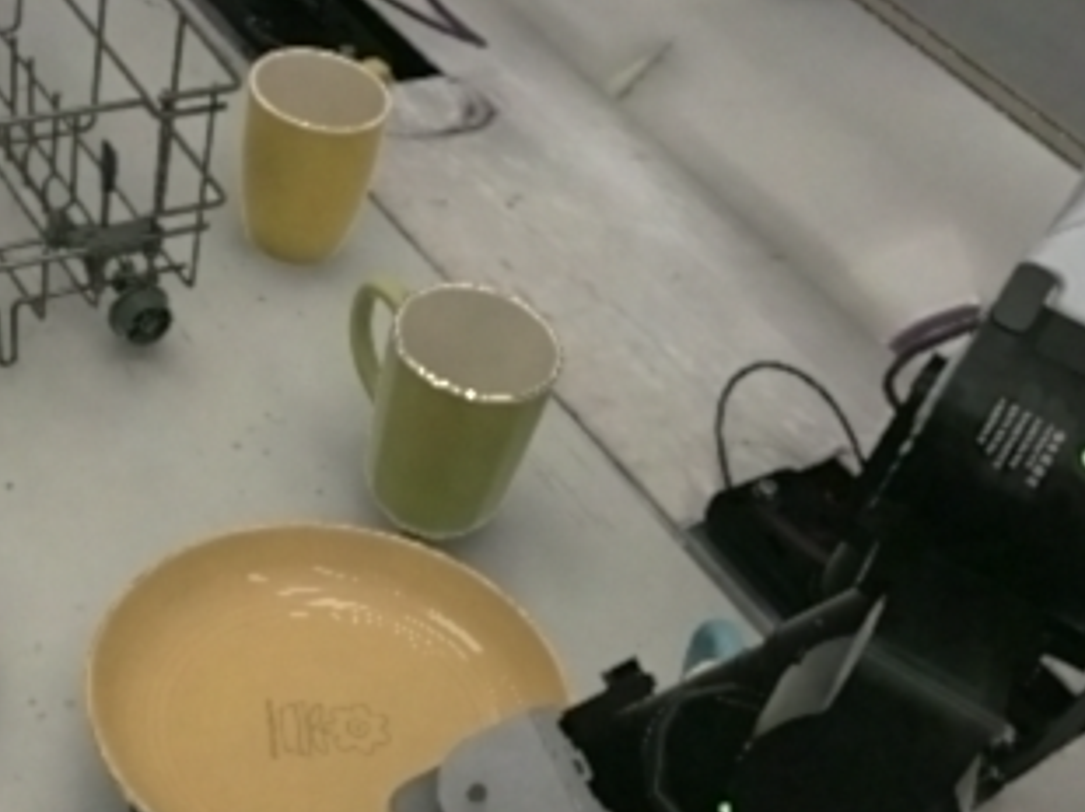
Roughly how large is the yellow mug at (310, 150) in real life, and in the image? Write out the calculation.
True span ~ 12.2 cm
Edges: (292, 265), (326, 52)
Span in the image = sqrt((326 - 292)**2 + (265 - 52)**2) = 216 px
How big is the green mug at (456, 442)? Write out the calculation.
True span ~ 12.4 cm
Edges: (456, 283), (456, 534)
Span in the image = 534 - 283 = 251 px
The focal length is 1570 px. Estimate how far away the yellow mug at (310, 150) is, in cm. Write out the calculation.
Depth = focal length * true span / span in the image = 1570 * 12.2 / 216 = 88.7 cm
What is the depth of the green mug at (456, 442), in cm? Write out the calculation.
Depth = focal length * true span / span in the image = 1570 * 12.4 / 251 = 77.6 cm
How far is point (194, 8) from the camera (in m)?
1.10
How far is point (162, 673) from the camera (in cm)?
64.9
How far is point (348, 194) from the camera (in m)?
0.89
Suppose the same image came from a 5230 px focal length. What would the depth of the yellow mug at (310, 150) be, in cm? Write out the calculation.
Depth = focal length * true span / span in the image = 5230 * 12.2 / 216 = 295.4 cm
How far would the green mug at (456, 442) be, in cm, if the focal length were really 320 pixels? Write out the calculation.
Depth = focal length * true span / span in the image = 320 * 12.4 / 251 = 15.8 cm
